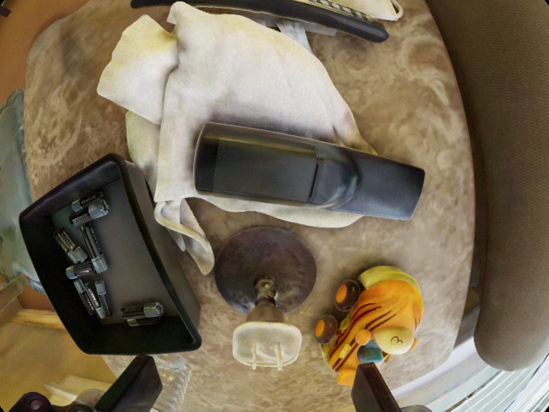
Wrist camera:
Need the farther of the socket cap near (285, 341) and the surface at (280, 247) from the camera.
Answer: The surface at (280, 247).
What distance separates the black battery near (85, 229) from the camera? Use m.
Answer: ~0.174m.
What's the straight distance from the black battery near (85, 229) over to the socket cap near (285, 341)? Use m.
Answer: ~0.204m.
